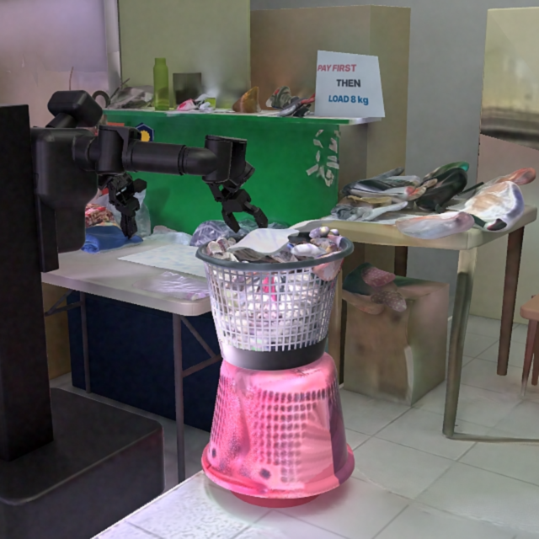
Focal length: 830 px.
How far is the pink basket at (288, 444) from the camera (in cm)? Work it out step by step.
Real size ≈ 39.3 cm
Opposite edges: (211, 432), (344, 422)
Size in the image = √((344 − 211)² + (432 − 422)²) = 133 px
Depth = focal length × real size / size in the image = 830 × 39.3 / 133 = 245.3 cm
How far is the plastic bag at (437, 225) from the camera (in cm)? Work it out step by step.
Real size ≈ 23.9 cm
Opposite edges: (397, 229), (474, 222)
Size in the image = √((474 − 397)² + (229 − 222)²) = 77 px
Depth = focal length × real size / size in the image = 830 × 23.9 / 77 = 257.6 cm
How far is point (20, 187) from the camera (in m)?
2.302
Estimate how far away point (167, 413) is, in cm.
339.1
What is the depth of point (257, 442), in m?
2.333
